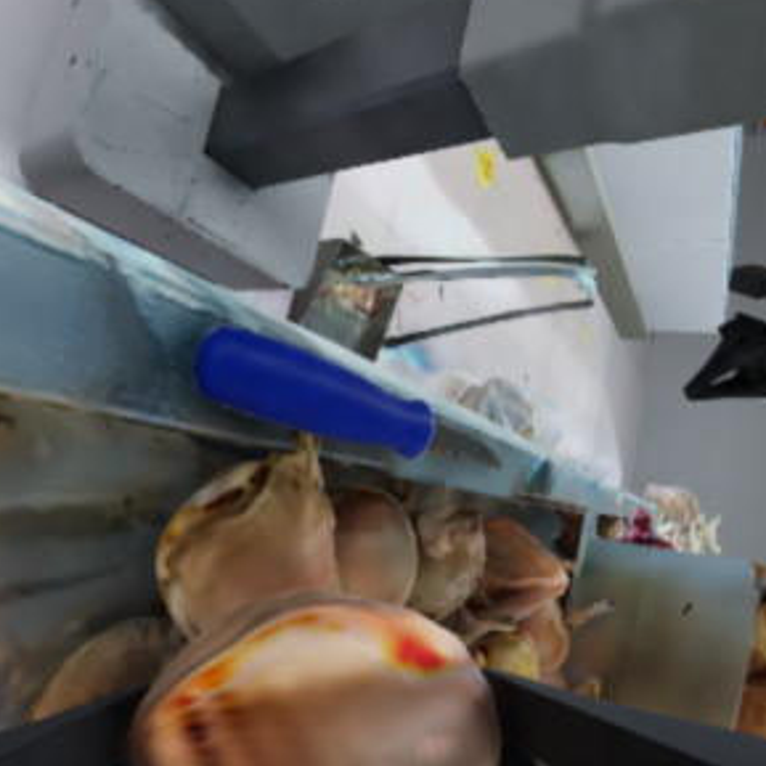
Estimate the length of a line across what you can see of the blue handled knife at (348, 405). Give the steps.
Real span ≈ 2.8 cm
Opposite edges: (337, 439), (359, 373)
Span in pixels = √((359 - 337)² + (439 - 373)²) = 70 px
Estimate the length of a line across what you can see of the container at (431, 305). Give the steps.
Real span ≈ 62.7 cm
Opposite edges: (294, 296), (542, 313)
Span in pixels = √((542 - 294)² + (313 - 296)²) = 249 px
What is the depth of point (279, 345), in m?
0.161
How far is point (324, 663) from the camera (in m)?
0.077
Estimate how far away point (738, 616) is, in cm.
48.6
